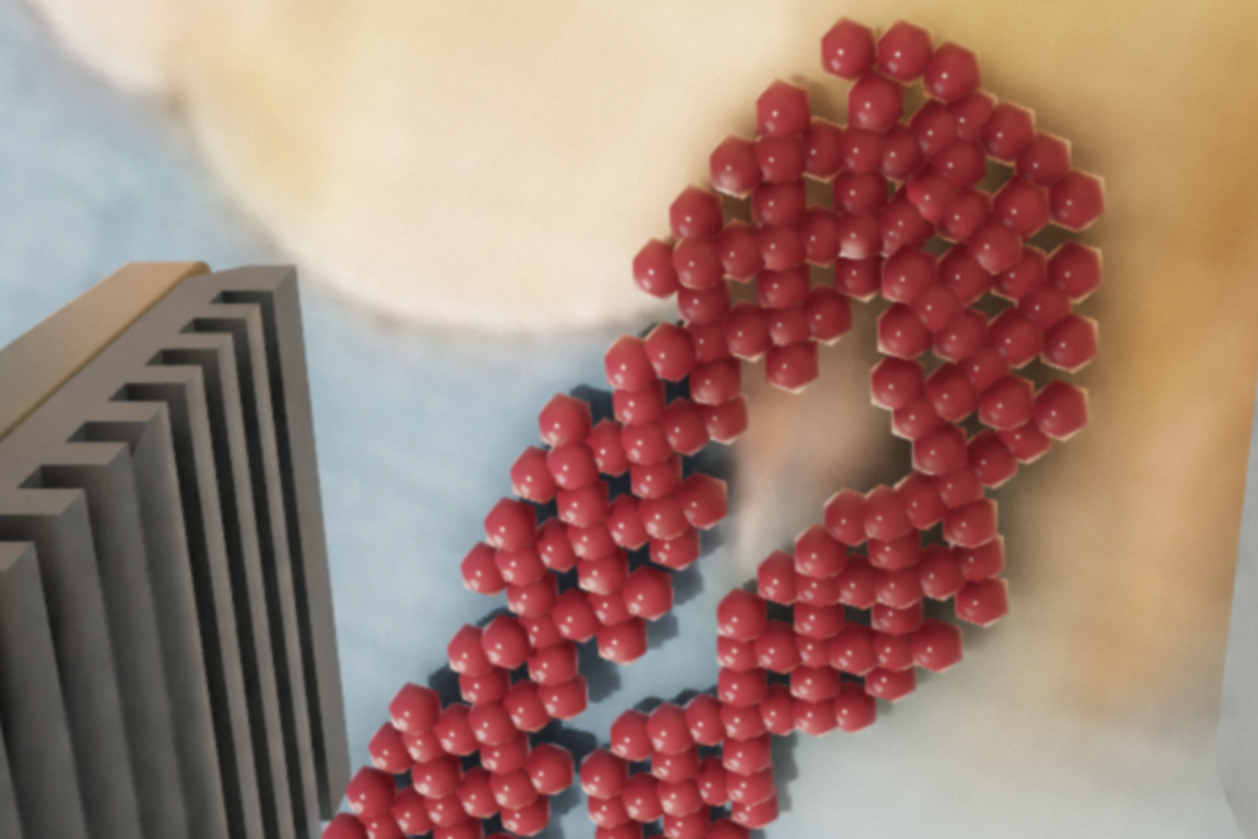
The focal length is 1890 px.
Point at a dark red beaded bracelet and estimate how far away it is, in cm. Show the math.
Position in the image: (870, 229)
Edges: (523, 451), (915, 690)
Span in pixels = √((915 - 523)² + (690 - 451)²) = 459 px
Physical span ≈ 2.9 cm
Distance = focal length × physical span / span in pixels = 1890 × 2.9 / 459 = 11.9 cm
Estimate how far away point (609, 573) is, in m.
0.12
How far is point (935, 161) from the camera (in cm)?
10.8
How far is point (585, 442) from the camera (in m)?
0.12
